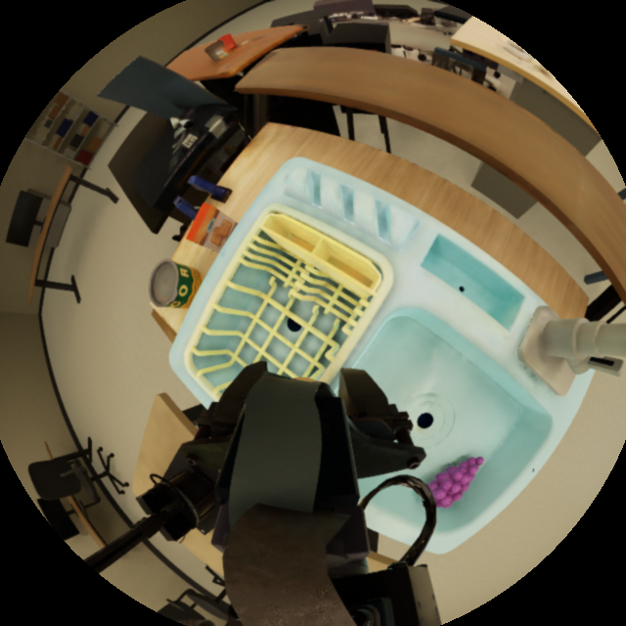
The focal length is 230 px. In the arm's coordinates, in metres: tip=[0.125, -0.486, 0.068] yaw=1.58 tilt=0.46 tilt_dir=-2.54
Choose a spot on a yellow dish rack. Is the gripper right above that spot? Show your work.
Yellow dish rack: at (295, 240)
Spot straight below the gripper: (331, 359)
Offset right in the image: about -0.032 m
Offset up in the image: about 0.118 m
Image right, in the arm's axes = (cos(yaw), sin(yaw)) = (cos(1.58), sin(1.58)) = (-0.009, 1.000)
Image up, in the arm's axes = (-sin(yaw), cos(yaw)) = (-1.000, -0.009)
Move = offset right * image right + offset up * image up = -0.032 * (-0.009, 1.000) + 0.118 * (-1.000, -0.009) = (-0.118, -0.033) m
New position = tip + move = (0.125, -0.486) + (-0.118, -0.033) = (0.007, -0.519) m
Length of the move = sqrt((-0.118)^2 + (-0.033)^2) = 0.123 m
Lined up (within 0.02 m)? 0.123 >= 0.02, so no
